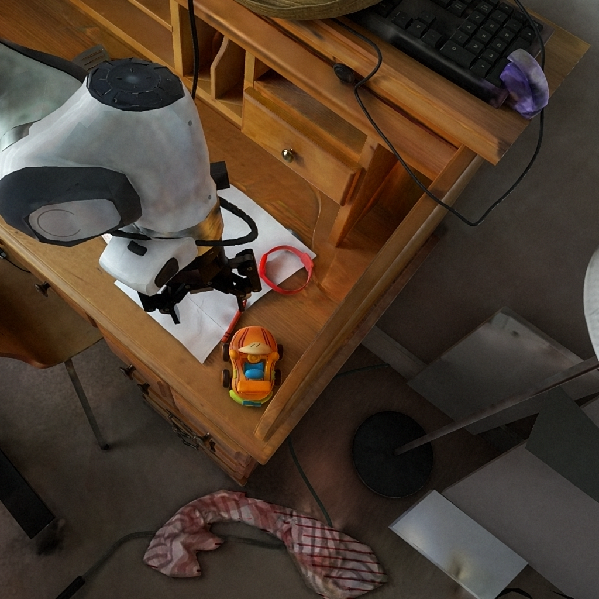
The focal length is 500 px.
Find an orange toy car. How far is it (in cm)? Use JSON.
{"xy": [247, 362], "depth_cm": 77.9}
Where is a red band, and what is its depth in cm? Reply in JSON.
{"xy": [304, 260], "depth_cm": 86.5}
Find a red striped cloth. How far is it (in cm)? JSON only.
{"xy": [323, 572], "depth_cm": 132.1}
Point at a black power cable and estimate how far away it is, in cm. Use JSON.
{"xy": [194, 32], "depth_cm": 61.6}
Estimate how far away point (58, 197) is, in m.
0.380
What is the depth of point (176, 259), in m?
0.481
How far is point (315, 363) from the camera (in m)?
0.582
